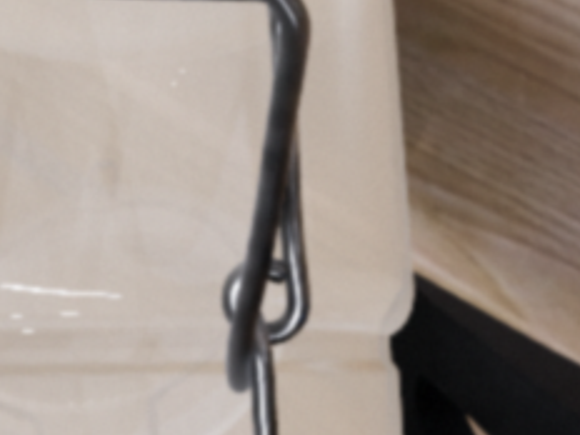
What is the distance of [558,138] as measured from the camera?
30.3 centimetres

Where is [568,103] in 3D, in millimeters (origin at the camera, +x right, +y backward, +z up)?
(95, -296, 41)

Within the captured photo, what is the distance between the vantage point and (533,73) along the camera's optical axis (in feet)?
0.97

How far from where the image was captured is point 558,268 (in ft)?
1.07

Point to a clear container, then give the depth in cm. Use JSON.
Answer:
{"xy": [181, 3], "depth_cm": 7.6}

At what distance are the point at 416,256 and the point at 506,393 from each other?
0.878 ft

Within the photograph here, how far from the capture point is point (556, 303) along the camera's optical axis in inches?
13.15

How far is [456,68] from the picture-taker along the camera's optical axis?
308 mm

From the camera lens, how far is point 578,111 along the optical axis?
0.971ft

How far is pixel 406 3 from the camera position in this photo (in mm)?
305

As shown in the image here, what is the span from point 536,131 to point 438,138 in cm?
3.6

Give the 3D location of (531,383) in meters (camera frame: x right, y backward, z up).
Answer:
(0.022, -0.083, -0.015)

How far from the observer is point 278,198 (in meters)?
0.05
